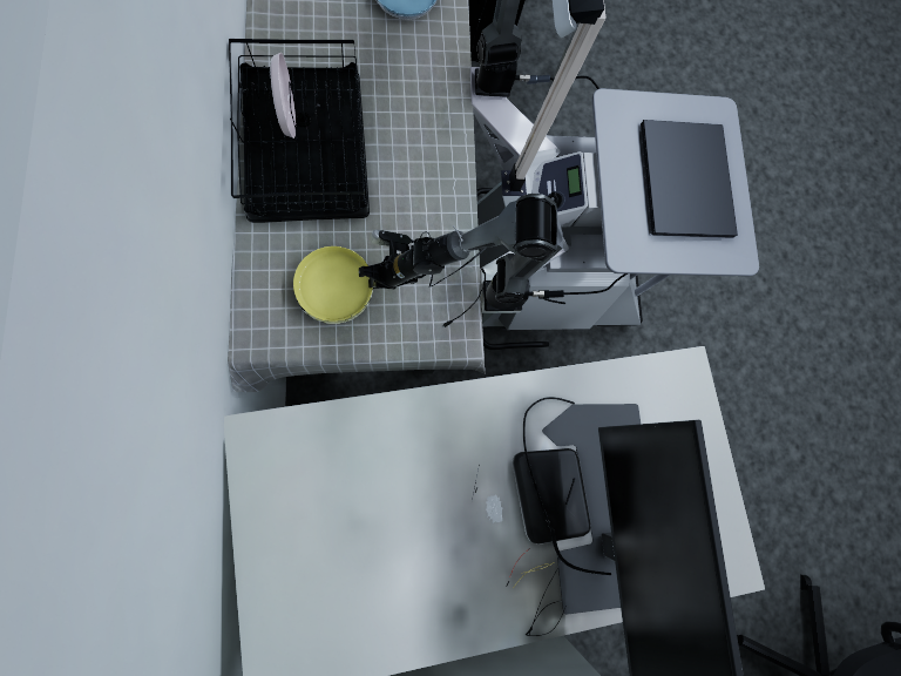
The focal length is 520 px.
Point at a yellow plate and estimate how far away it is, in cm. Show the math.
Location: (319, 279)
Endpoints: (324, 247), (339, 320)
Span in the image = √((339 − 324)² + (320 − 247)²) = 75 px
Physical span ≈ 18.0 cm
Distance from the camera = focal length × physical span ÷ span in the image = 520 × 18.0 ÷ 75 = 124.8 cm
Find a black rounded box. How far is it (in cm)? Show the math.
Location: (557, 480)
Endpoints: (551, 449), (573, 537)
Span in the image = √((573 − 551)² + (537 − 449)²) = 91 px
Physical span ≈ 20.1 cm
Distance from the camera = focal length × physical span ÷ span in the image = 520 × 20.1 ÷ 91 = 114.9 cm
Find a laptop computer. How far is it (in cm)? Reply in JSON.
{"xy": [693, 187], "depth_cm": 135.0}
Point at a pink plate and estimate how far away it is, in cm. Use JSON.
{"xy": [282, 88], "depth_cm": 127.1}
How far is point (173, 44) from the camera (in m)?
0.899
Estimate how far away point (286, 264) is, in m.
1.252
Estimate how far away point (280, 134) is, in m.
1.304
